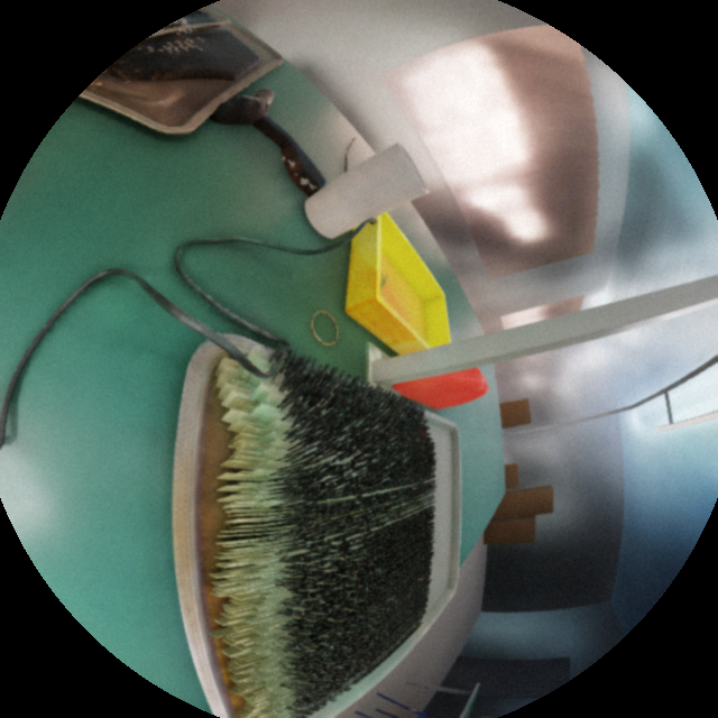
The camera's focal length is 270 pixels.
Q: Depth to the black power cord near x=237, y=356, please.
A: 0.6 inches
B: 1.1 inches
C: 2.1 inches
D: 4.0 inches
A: D
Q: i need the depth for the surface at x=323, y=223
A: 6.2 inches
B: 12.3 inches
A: B
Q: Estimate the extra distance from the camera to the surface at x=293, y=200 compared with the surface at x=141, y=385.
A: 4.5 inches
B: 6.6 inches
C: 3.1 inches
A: B
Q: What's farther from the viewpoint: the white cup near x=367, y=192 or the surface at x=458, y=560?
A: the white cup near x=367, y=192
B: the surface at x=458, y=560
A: B
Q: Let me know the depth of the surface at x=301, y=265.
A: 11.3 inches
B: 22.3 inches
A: A
